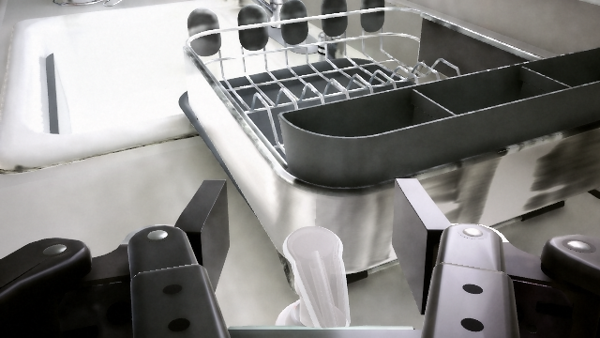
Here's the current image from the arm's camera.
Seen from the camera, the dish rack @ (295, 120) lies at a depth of 0.295 m.
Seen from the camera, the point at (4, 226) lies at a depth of 0.440 m.
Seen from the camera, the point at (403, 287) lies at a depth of 0.374 m.
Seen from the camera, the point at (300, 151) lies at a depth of 0.281 m.
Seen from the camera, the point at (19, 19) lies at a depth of 1.033 m.
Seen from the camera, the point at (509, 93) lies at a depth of 0.364 m.
